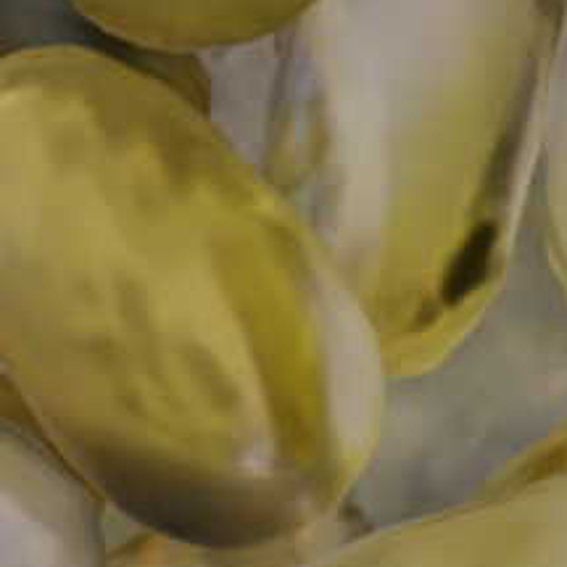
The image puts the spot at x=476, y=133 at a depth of 49.9 centimeters.
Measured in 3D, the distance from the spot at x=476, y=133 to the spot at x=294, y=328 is 9.5 centimeters.
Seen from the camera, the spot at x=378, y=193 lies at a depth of 48.9 centimeters.
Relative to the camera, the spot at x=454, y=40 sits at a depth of 50.4 centimeters.
